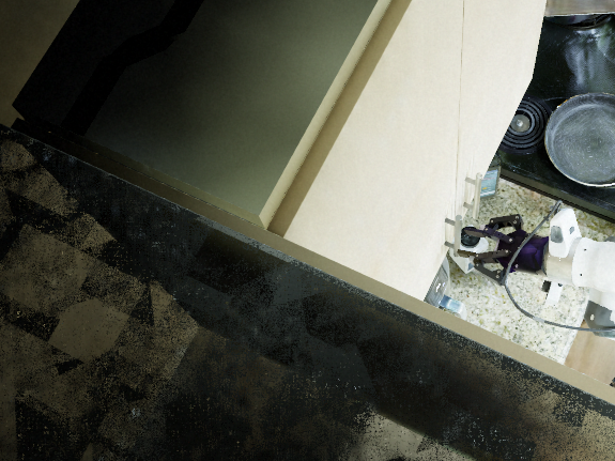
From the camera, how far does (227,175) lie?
32.71 inches

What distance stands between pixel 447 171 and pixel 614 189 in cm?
112.0

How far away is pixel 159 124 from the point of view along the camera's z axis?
858 millimetres

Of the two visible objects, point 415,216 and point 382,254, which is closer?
point 382,254

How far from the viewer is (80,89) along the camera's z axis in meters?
0.884

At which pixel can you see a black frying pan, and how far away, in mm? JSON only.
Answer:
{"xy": [590, 135], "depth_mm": 2503}

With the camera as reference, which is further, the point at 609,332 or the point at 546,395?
the point at 609,332

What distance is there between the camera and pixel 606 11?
5.835 ft

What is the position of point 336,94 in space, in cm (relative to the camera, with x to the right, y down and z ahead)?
(2.7, -12.9, 87.3)

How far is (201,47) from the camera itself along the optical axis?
34.69 inches

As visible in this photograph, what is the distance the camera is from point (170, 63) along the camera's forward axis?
880 mm

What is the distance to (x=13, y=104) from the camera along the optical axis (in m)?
0.888

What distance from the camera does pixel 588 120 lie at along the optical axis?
2518 millimetres

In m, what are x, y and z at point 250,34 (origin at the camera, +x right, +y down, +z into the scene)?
(-0.054, -0.187, 0.879)

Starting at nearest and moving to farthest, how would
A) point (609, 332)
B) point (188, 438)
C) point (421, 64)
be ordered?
1. point (188, 438)
2. point (421, 64)
3. point (609, 332)

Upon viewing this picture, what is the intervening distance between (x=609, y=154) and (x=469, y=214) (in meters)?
0.402

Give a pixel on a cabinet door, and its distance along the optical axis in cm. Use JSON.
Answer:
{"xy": [507, 49], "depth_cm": 155.4}

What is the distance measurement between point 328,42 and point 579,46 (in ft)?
6.342

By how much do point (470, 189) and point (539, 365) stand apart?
1.099 meters
